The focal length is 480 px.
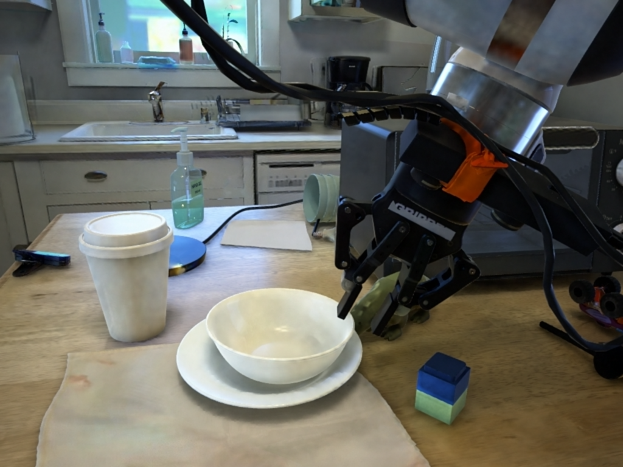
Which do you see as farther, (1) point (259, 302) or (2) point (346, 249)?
(1) point (259, 302)

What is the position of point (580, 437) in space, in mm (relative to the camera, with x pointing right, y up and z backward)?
(213, -162, -377)

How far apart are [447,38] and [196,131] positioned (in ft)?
6.598

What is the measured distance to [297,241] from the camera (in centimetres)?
77.9

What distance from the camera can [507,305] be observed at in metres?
0.588

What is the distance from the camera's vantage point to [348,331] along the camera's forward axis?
0.437 metres

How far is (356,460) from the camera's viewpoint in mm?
346

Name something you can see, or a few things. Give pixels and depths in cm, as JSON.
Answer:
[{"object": "coffee maker", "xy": [342, 68], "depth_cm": 211.7}, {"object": "green tumbler", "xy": [310, 203], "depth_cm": 91.6}, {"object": "white lidded paper cup", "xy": [145, 291], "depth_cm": 47.4}, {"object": "dish rack", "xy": [250, 116], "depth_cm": 205.9}, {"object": "blue toy brick", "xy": [433, 378], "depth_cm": 38.5}, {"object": "cup lid", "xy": [134, 242], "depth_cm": 45.0}]

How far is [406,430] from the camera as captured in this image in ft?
1.250

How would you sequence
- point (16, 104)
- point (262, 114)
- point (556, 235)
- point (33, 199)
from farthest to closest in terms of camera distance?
point (262, 114), point (33, 199), point (16, 104), point (556, 235)

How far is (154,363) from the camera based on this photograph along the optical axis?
45.5 centimetres

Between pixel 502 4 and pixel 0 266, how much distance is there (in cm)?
198.8

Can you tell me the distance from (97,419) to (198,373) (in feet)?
0.279

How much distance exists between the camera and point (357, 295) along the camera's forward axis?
417 millimetres

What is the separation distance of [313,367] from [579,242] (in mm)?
222

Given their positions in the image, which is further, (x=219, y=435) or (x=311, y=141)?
(x=311, y=141)

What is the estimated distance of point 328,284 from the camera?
63.6 cm

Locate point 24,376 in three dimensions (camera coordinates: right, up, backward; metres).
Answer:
(-0.264, -0.132, -0.437)
